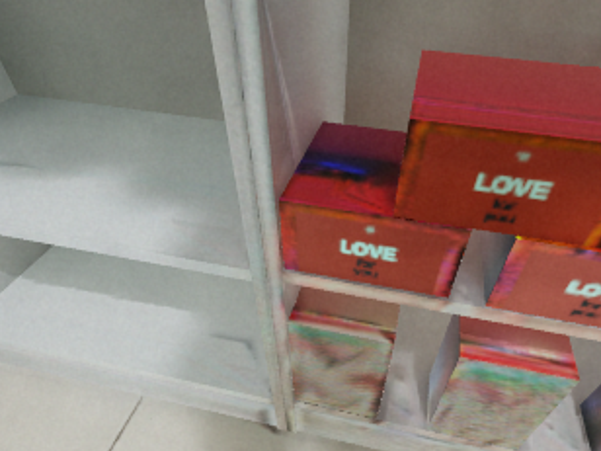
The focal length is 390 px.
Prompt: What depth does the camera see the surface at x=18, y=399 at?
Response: Its depth is about 0.638 meters.

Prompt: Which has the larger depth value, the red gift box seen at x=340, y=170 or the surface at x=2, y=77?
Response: The surface at x=2, y=77.

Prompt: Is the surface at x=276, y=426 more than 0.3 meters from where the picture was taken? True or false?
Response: True

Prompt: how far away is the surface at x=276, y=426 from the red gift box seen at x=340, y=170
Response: 0.430 meters

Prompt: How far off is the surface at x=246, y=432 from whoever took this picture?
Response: 0.572 meters from the camera.

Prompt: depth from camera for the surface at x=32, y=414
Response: Depth: 0.616 meters.

